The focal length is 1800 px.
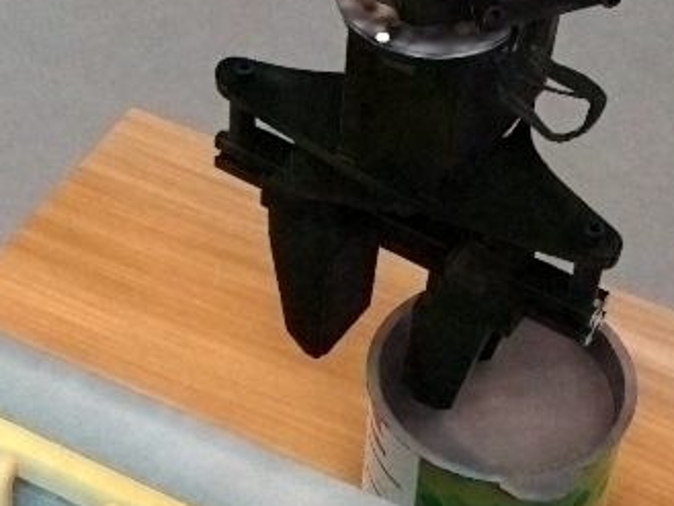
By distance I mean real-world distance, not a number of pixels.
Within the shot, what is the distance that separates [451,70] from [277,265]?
3.31 inches

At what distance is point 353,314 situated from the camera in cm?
45.6

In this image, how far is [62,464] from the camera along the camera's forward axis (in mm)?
366

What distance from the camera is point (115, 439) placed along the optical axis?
38.3 cm

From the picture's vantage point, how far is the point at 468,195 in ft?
1.308

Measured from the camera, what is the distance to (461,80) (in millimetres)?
374

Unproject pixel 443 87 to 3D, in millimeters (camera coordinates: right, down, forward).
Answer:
(22, -35, 375)

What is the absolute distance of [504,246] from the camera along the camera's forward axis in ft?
1.320

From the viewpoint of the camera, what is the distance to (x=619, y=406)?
0.435 meters

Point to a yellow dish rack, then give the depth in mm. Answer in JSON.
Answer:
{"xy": [35, 457], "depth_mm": 368}

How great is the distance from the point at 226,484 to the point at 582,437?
101 mm

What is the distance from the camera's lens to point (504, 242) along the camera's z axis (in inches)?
15.81

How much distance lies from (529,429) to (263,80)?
106 mm

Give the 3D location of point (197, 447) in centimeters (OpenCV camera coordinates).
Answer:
(-2.9, 4.1, 38.2)
